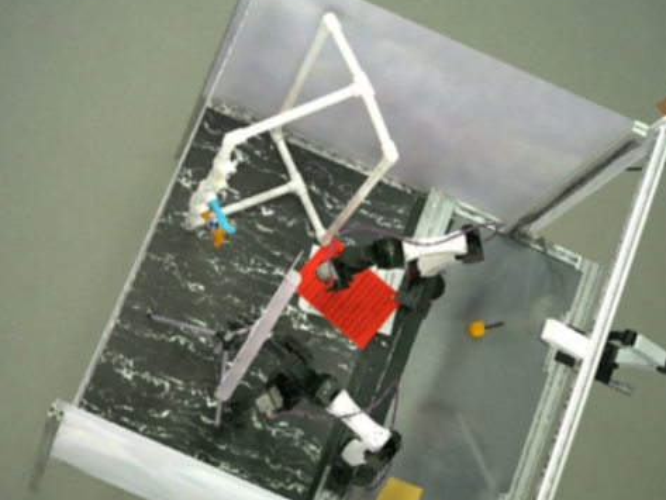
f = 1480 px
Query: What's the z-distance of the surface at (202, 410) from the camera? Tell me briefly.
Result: About 14.2 ft.
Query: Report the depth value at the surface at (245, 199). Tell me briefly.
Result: Estimated at 14.7 ft.
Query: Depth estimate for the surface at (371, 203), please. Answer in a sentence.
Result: I'd say 15.1 ft.
